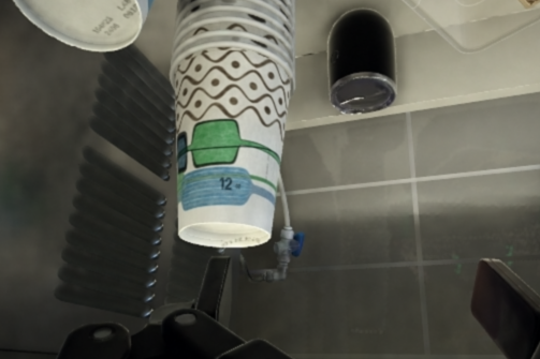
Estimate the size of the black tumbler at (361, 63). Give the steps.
Actual size ≈ 12.6 cm
Opposite edges: (359, 8), (363, 113)
Apparent size = √((363 - 359)² + (113 - 8)²) = 105 px
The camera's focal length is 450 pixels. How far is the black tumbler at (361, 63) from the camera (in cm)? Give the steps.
Depth = focal length × actual size / apparent size = 450 × 12.6 / 105 = 54.0 cm
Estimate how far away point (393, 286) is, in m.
0.521
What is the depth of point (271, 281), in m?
0.555
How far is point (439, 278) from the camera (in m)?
0.509
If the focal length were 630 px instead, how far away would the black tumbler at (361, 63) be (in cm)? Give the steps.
Depth = focal length × actual size / apparent size = 630 × 12.6 / 105 = 75.6 cm
